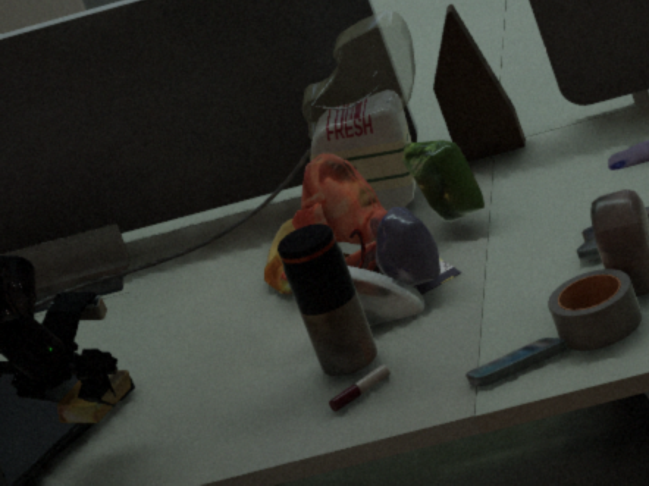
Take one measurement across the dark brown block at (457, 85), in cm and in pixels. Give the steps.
Physical span ≈ 8.2 cm
Edge pixels: (434, 94), (494, 73)
Span in pixels = √((494 - 434)² + (94 - 73)²) = 64 px
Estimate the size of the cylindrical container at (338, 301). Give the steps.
Physical span ≈ 18.8 cm
Edge pixels: (300, 227), (353, 372)
Span in pixels = √((353 - 300)² + (372 - 227)²) = 154 px
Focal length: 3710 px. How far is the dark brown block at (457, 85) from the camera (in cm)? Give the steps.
Distance from the camera = focal length × physical span / span in pixels = 3710 × 8.2 / 64 = 475.3 cm
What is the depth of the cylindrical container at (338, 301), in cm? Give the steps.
Distance from the camera = focal length × physical span / span in pixels = 3710 × 18.8 / 154 = 452.9 cm
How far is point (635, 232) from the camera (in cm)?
440.8
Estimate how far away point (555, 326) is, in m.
4.385
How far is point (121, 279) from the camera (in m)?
4.986
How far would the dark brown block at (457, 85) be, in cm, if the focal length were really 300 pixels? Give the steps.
Distance from the camera = focal length × physical span / span in pixels = 300 × 8.2 / 64 = 38.4 cm
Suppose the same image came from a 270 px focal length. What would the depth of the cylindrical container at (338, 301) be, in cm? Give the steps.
Distance from the camera = focal length × physical span / span in pixels = 270 × 18.8 / 154 = 33.0 cm
